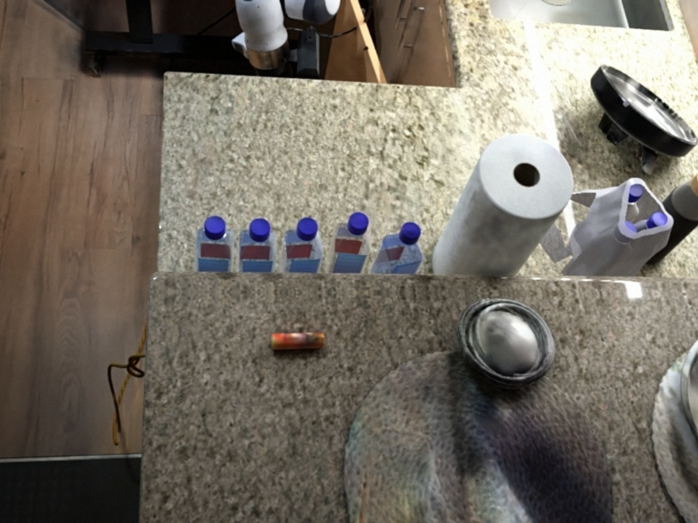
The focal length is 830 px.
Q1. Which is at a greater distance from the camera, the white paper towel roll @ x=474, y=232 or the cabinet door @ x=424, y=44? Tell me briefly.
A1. It's the cabinet door.

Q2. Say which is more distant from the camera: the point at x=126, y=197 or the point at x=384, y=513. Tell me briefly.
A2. The point at x=126, y=197 is further away.

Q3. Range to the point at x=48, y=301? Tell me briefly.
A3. 2.19 meters from the camera.

